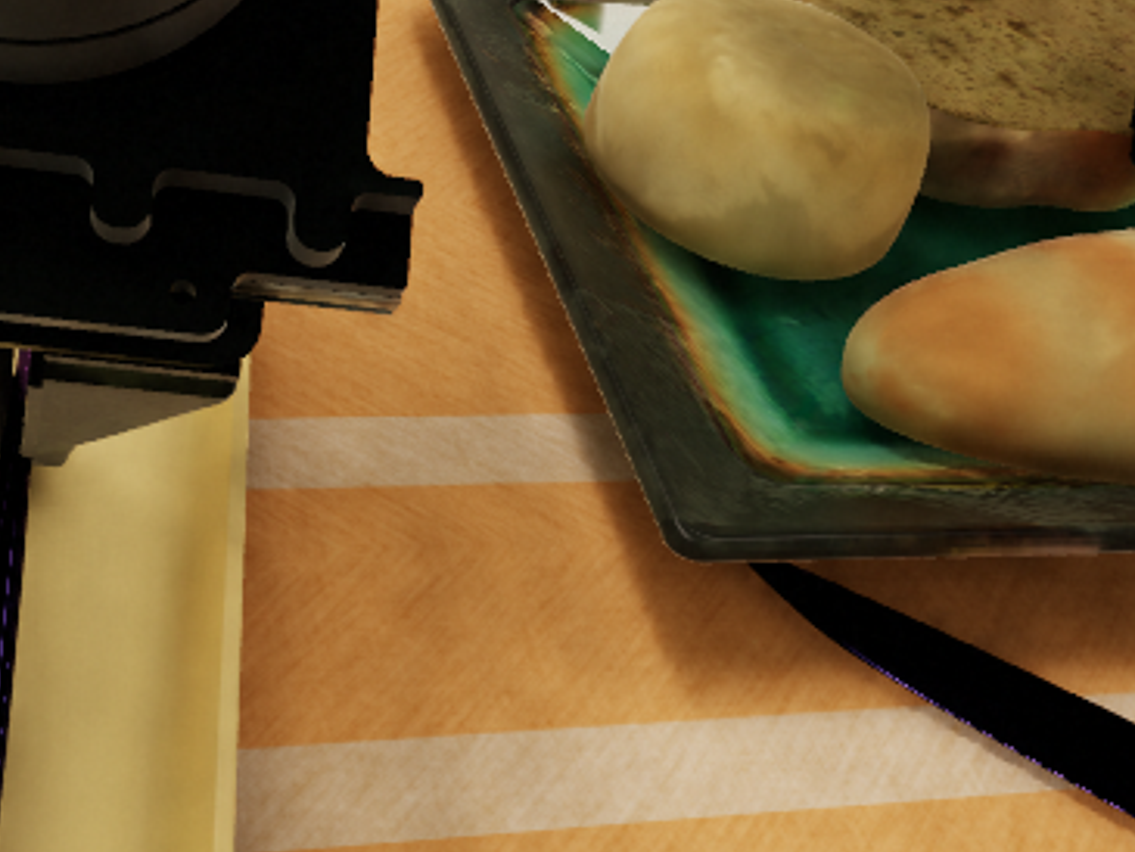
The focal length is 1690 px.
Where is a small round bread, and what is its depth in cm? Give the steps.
Position in the image: (713, 119)
Edge pixels: (609, 56), (911, 206)
Apparent span = √((911 − 609)² + (206 − 56)²) = 337 px
True span ≈ 6.4 cm
Depth = focal length × true span / apparent span = 1690 × 6.4 / 337 = 32.1 cm
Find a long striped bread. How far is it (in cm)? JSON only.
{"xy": [1024, 349], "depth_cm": 27.9}
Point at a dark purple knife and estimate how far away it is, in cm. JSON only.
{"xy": [1021, 722], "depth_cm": 25.9}
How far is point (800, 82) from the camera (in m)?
0.31
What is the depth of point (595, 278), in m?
0.29
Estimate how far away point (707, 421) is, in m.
0.28
